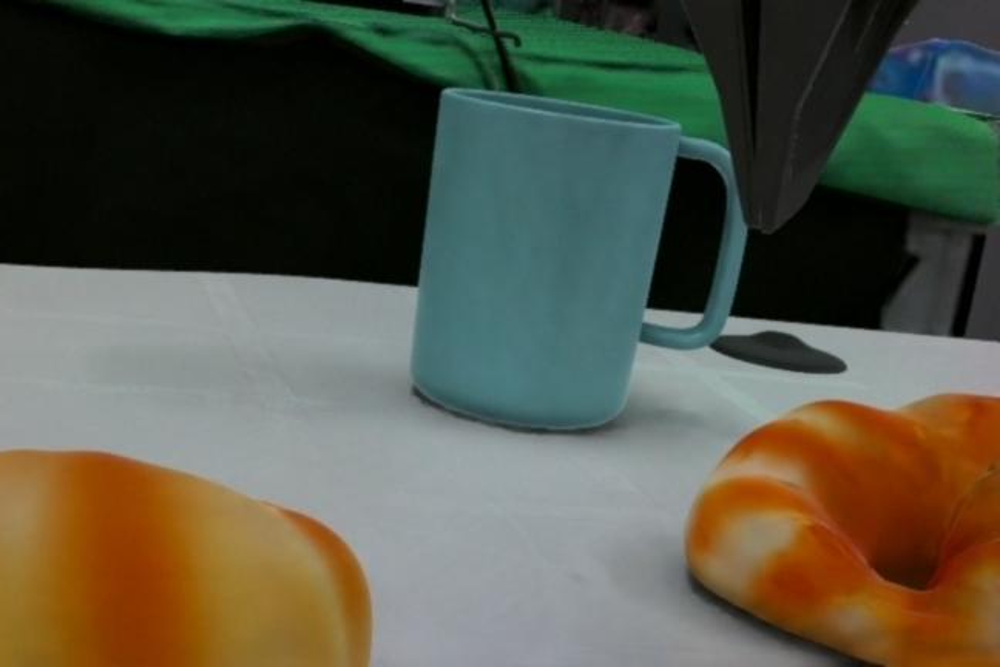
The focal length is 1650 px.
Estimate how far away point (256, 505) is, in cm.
27.3
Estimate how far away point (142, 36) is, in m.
0.874
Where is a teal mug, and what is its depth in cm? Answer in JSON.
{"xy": [531, 334], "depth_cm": 50.2}
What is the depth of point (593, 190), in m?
0.493
